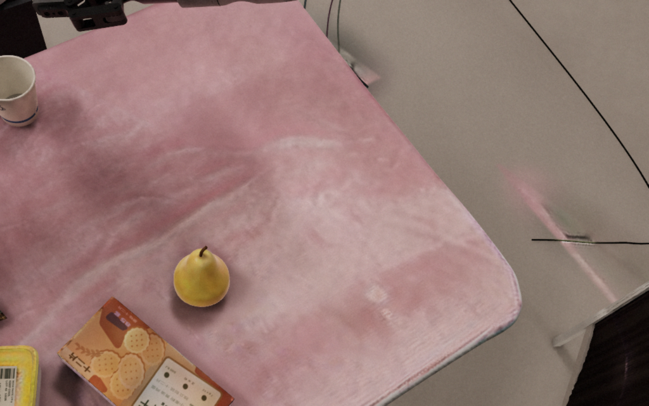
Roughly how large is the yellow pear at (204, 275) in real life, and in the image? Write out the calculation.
Physical size ~ 7.2 cm
Endpoints: (181, 299), (221, 259)
Size in pixels = sqrt((221 - 181)**2 + (299 - 259)**2) = 57 px
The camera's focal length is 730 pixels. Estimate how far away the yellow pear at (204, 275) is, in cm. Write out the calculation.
Distance = focal length * physical size / size in pixels = 730 * 7.2 / 57 = 92.2 cm
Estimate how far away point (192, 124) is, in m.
1.08
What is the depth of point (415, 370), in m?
0.98
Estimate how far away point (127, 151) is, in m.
1.05
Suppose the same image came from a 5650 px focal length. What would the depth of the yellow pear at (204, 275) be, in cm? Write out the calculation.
Distance = focal length * physical size / size in pixels = 5650 * 7.2 / 57 = 713.7 cm
